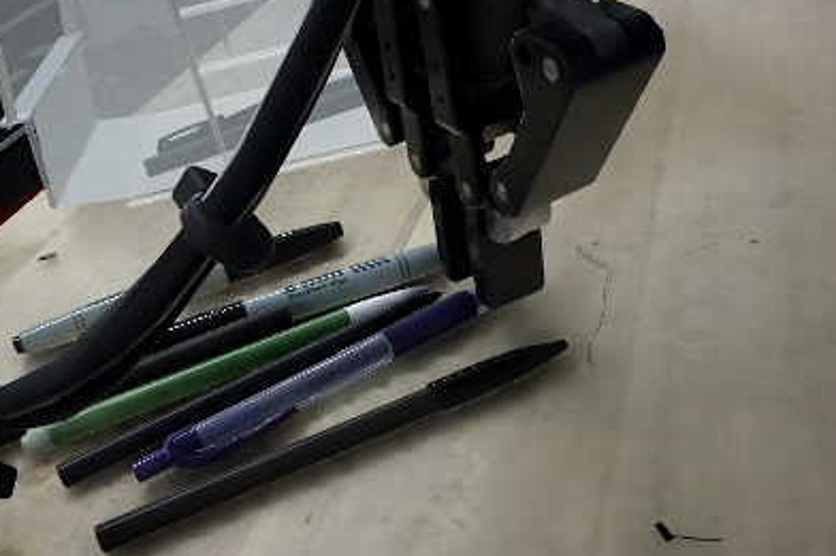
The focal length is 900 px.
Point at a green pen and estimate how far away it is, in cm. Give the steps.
Pixel: (293, 339)
Opposite edges: (23, 445), (430, 287)
Span in the image = √((430 - 23)² + (445 - 287)²) = 437 px
True span ≈ 14.7 cm
Distance = focal length · true span / span in the image = 900 · 14.7 / 437 = 30.3 cm
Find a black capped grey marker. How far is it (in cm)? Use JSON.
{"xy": [316, 288], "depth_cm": 32.1}
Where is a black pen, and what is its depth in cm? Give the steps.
Pixel: (382, 418)
Opposite edges: (97, 540), (436, 397)
Span in the image = √((436 - 97)² + (540 - 397)²) = 368 px
True span ≈ 10.4 cm
Distance = focal length · true span / span in the image = 900 · 10.4 / 368 = 25.4 cm
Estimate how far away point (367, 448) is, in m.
0.265
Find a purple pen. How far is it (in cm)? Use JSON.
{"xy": [218, 433], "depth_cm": 27.2}
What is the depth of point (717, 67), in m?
0.425
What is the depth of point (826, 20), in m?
0.441
